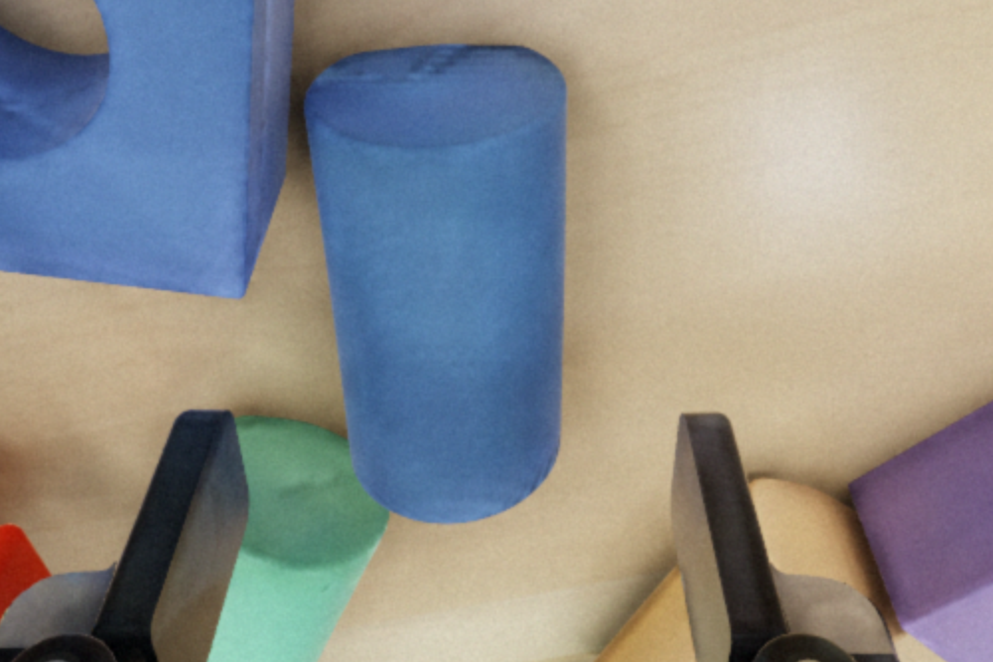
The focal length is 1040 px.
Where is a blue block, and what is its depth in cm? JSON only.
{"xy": [439, 255], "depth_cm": 15.4}
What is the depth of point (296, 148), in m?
0.186
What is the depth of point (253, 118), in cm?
14.6
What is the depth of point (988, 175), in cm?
19.0
